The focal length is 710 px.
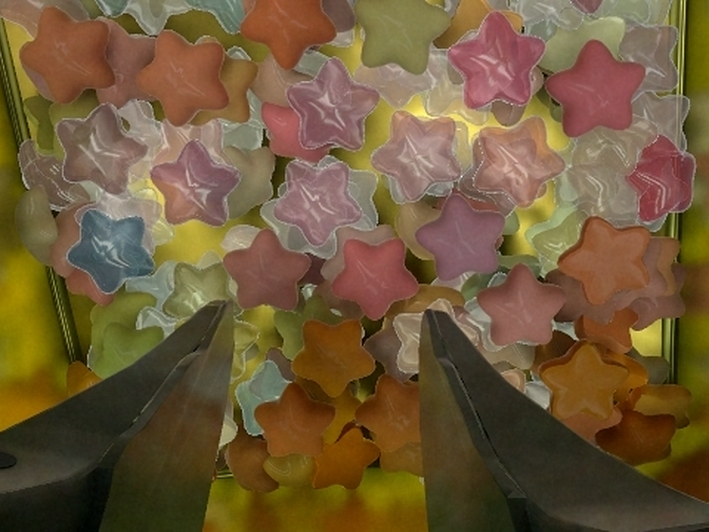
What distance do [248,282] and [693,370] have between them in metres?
0.115

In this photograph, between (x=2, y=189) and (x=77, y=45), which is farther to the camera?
(x=2, y=189)

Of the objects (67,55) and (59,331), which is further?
(59,331)

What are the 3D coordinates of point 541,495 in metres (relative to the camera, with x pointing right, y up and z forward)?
(0.018, -0.022, 0.069)

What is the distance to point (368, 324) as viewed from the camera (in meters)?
0.191

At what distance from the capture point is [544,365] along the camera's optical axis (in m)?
0.166

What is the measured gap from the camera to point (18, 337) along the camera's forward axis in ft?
0.569

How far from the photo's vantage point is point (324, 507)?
18.9 centimetres

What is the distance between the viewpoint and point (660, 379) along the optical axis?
18.6 cm

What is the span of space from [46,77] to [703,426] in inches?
6.92

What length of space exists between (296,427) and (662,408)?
0.094m

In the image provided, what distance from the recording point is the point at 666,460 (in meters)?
0.190

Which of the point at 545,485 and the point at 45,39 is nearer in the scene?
the point at 545,485

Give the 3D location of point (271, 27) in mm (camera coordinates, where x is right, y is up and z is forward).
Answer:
(-17, 49, 145)

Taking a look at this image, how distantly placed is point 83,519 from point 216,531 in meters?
0.122

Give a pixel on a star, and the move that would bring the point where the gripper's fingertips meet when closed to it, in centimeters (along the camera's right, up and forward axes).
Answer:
(324, 346), offset (-0.1, -1.5, 2.8)

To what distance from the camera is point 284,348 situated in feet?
0.593

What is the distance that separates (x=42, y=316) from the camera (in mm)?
186
